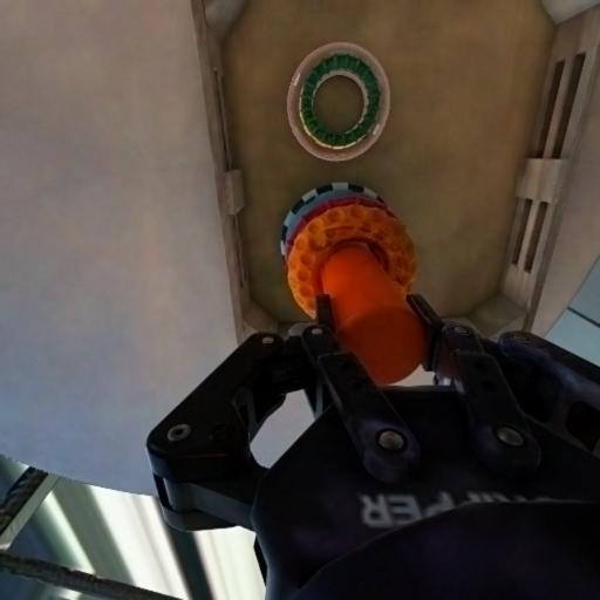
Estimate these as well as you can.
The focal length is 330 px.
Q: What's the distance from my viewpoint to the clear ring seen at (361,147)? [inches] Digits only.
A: 10.9
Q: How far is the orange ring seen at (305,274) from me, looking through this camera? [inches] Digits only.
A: 8.8
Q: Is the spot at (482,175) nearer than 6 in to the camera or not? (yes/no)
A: No
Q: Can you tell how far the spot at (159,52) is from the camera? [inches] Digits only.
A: 10.7
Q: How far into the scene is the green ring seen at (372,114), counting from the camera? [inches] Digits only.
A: 10.2
